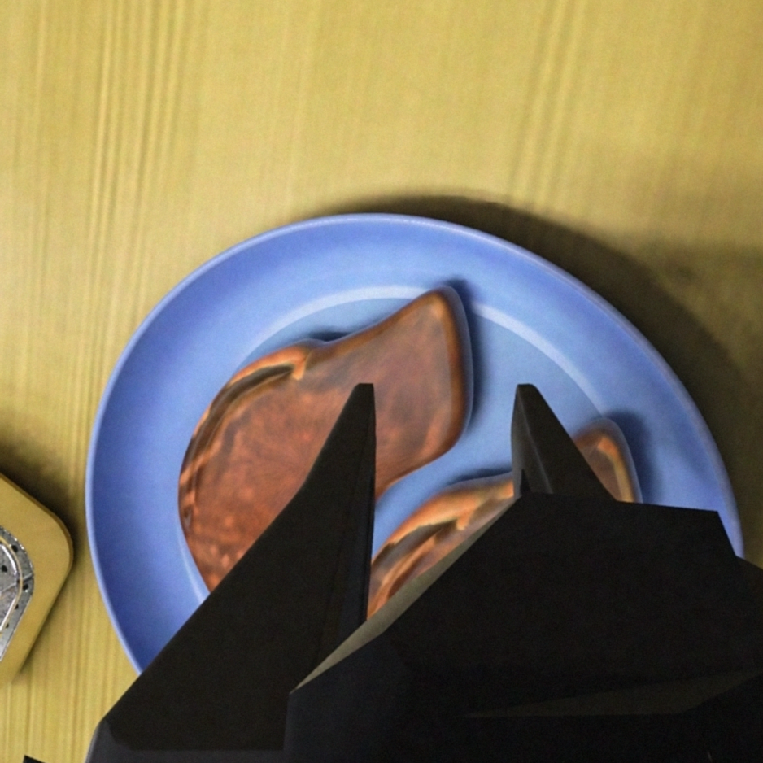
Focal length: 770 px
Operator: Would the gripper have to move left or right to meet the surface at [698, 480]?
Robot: right
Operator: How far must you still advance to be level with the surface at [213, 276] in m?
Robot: 0.097 metres
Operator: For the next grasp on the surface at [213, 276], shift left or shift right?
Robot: left
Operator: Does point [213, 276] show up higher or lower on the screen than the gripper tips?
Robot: higher
